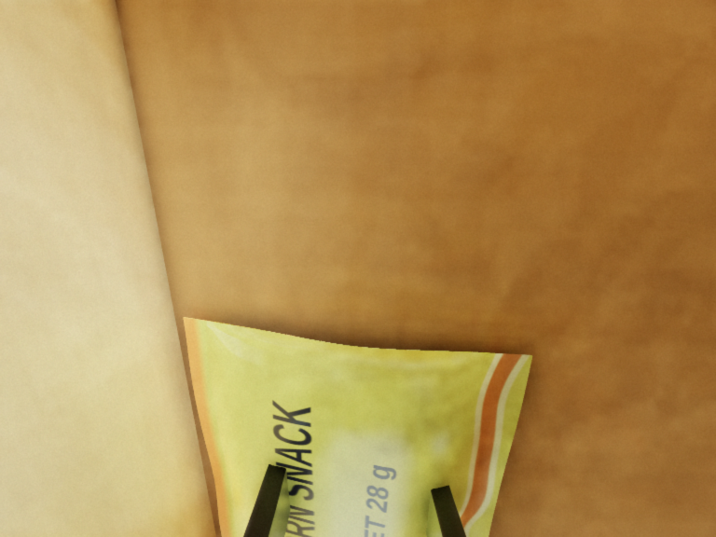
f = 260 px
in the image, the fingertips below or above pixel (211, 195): Below
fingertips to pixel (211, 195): 5.0 centimetres to the left; 10.5 centimetres up; 1.5 centimetres forward
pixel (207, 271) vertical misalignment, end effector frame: 7.7 centimetres up
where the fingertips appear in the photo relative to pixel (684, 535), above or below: Above
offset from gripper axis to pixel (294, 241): 2.1 centimetres to the left; 8.9 centimetres up
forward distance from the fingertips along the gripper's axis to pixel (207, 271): 1.6 centimetres
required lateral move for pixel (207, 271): Left
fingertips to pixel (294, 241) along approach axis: 1.0 centimetres
